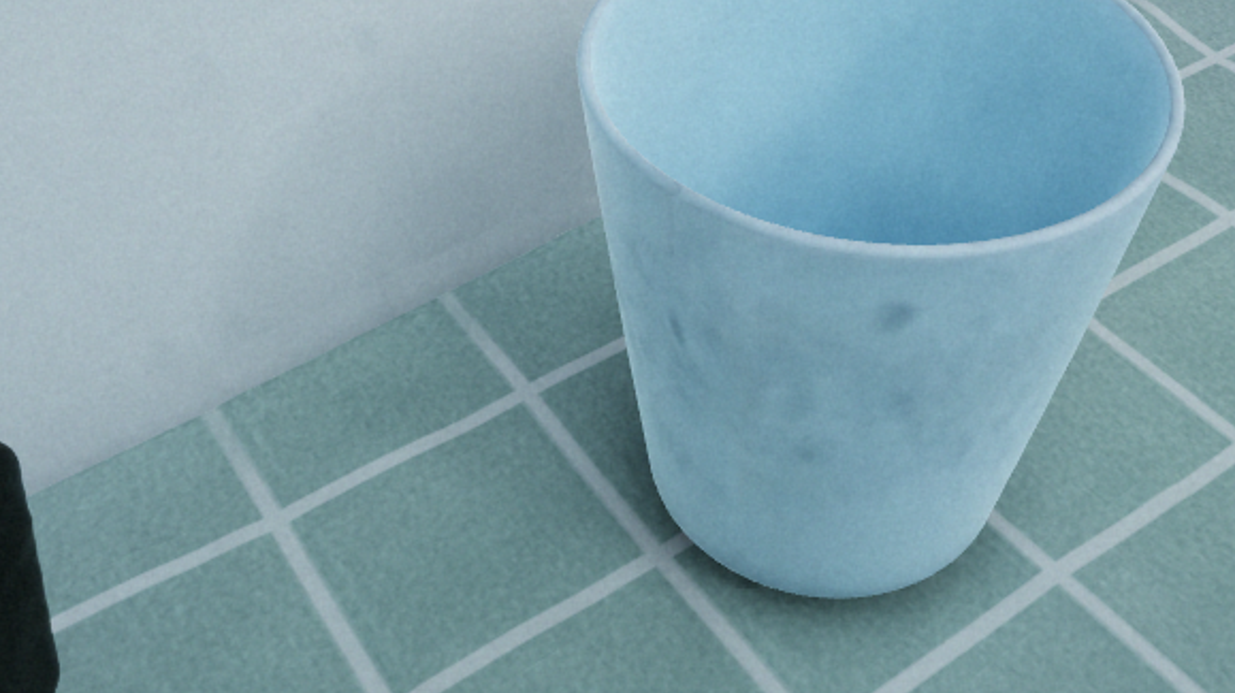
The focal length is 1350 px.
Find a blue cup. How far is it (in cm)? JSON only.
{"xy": [933, 259], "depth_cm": 14.2}
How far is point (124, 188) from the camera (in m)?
0.203
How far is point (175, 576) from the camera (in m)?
0.207
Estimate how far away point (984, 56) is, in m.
0.201
